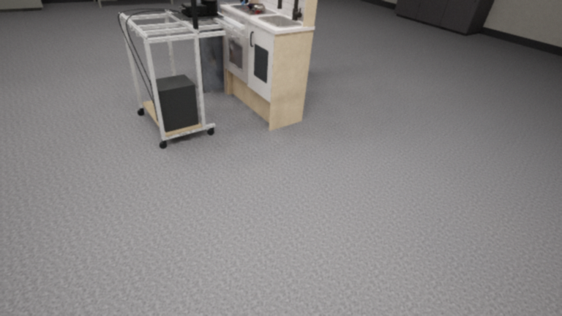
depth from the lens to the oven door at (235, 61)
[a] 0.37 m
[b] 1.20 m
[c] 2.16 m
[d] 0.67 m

c

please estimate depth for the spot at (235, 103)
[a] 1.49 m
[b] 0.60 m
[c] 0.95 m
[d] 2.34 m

d

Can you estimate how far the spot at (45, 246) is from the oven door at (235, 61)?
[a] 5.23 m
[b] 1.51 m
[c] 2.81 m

b

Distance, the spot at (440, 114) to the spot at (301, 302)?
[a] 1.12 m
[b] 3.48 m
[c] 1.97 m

c

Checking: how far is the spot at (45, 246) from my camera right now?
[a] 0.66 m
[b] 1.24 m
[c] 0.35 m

b

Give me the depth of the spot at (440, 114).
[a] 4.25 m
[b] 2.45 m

b

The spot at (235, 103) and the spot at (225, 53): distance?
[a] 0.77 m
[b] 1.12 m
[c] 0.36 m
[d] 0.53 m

c

